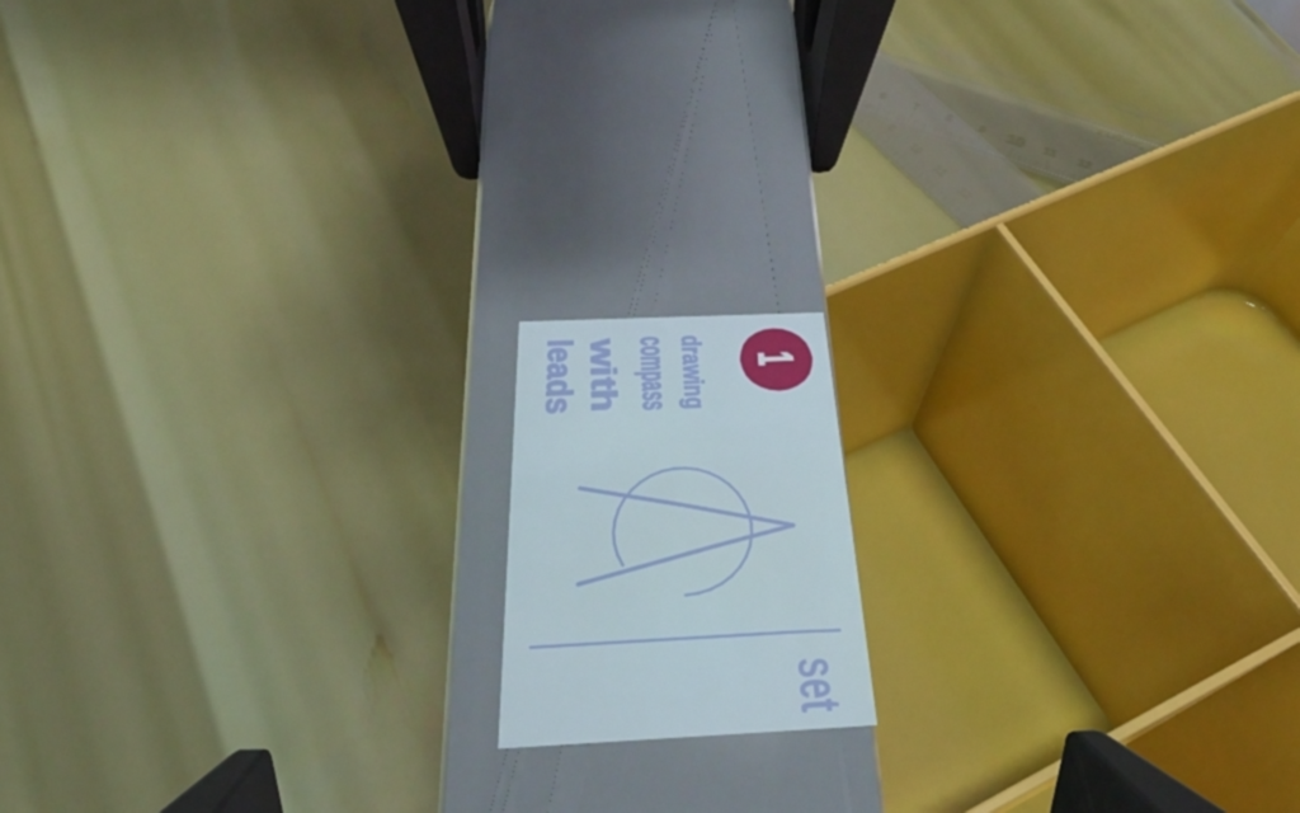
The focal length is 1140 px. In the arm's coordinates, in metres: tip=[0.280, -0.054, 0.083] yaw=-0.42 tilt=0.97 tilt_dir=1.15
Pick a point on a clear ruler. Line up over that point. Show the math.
Clear ruler: at (975, 177)
Where the gripper would land: (669, 802)
Error right in the image ≈ 0.096 m
Error up in the image ≈ 0.189 m
Image right, in the arm's axes = (cos(yaw), sin(yaw)) = (cos(-0.42), sin(-0.42)) = (0.913, -0.408)
Image up, in the arm's axes = (-sin(yaw), cos(yaw)) = (0.408, 0.913)
Move = error right × image right + error up × image up = 0.096 × (0.913, -0.408) + 0.189 × (0.408, 0.913) = (0.165, 0.133) m
Goal = tip + move = (0.280, -0.054) + (0.165, 0.133) = (0.445, 0.079) m
Length of the move = √(0.165² + 0.133²) = 0.212 m
Lined up before the move (within 0.02 m)? 0.212 ≥ 0.02, so no
